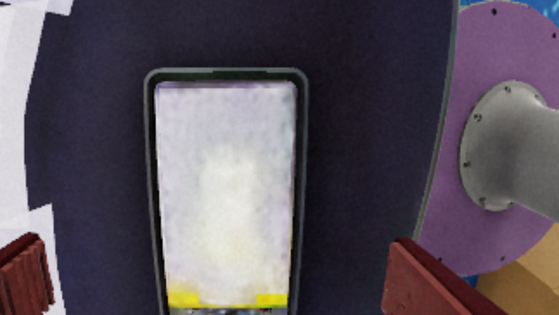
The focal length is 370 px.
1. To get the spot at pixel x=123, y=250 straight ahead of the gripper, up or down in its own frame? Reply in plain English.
In the gripper's own frame, the vertical direction toward the spot at pixel x=123, y=250 is down.
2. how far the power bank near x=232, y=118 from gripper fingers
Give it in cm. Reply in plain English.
Straight-line range from the fingertips to the power bank near x=232, y=118: 6.7 centimetres.
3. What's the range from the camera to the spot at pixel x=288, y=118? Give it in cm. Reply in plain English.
From where the picture was taken, the spot at pixel x=288, y=118 is about 14.3 centimetres away.
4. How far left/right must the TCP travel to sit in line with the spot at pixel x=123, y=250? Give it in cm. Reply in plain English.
In the left-right direction, the spot at pixel x=123, y=250 is displaced from the claw by 4.8 centimetres left.
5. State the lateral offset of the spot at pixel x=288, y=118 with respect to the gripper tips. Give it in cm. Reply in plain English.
The lateral shift required before the jaws line up with the spot at pixel x=288, y=118 is 2.6 centimetres right.
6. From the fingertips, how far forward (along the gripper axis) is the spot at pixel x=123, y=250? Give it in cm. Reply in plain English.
Along the tool axis, the spot at pixel x=123, y=250 sits beyond the tool tip by 7.3 centimetres.
